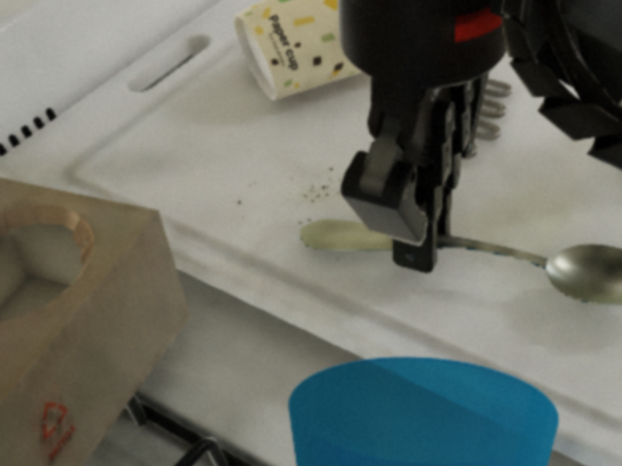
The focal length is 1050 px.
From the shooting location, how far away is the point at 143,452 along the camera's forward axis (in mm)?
570

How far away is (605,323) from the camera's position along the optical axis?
514 mm

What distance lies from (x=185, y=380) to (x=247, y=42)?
0.798 feet

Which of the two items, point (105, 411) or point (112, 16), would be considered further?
point (112, 16)

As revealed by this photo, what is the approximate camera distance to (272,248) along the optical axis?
0.583m

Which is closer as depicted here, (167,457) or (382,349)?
(382,349)

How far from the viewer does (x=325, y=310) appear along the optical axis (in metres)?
0.543

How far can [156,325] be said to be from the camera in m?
0.546

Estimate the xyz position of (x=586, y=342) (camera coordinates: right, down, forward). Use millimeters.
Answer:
(134, 53, 506)

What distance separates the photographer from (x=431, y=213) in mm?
499

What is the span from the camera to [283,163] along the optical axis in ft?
2.099

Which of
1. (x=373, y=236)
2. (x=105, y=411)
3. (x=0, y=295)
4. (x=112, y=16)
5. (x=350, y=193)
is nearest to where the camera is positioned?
(x=350, y=193)

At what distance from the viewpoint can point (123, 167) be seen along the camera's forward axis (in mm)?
655

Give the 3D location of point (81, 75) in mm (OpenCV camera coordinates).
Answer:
(-157, -108, 728)

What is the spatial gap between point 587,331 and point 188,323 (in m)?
0.229

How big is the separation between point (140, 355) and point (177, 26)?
0.327 meters

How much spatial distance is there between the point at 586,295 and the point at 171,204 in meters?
0.250
